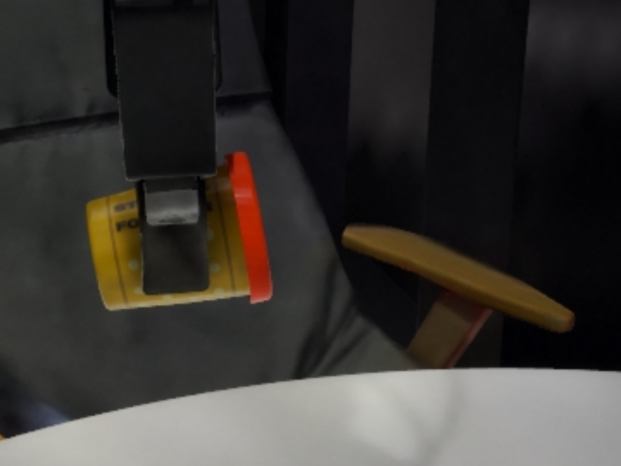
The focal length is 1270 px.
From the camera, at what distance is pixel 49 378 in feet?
4.831

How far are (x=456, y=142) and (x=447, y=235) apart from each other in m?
0.176

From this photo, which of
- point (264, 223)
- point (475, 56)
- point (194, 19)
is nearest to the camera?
point (194, 19)

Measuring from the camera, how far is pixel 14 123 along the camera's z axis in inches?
59.76

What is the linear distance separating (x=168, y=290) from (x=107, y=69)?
7.3cm

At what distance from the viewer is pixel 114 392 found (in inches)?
59.27

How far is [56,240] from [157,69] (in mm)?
1201

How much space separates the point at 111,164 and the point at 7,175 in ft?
0.452

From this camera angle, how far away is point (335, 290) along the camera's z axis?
170.4 centimetres

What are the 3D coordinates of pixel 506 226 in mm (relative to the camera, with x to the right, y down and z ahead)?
(366, -11, 2359)

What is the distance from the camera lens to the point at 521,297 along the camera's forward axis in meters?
1.475

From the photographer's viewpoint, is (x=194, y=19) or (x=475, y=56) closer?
(x=194, y=19)

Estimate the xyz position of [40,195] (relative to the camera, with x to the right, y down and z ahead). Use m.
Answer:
(-0.324, -0.045, 1.528)

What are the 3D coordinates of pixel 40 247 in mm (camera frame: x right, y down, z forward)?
(-319, 17, 1506)

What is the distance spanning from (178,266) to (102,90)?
1226 millimetres

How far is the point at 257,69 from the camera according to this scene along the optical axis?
68.60 inches

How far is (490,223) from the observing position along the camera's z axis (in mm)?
2347

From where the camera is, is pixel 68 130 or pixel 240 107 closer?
pixel 68 130

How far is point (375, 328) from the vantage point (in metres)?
1.681

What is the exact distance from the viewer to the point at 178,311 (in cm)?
159.4

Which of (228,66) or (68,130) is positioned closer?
(68,130)

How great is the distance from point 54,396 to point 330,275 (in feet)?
1.390

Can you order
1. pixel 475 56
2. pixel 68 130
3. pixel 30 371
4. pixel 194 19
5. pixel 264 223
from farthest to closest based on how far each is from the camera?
pixel 475 56 → pixel 264 223 → pixel 68 130 → pixel 30 371 → pixel 194 19
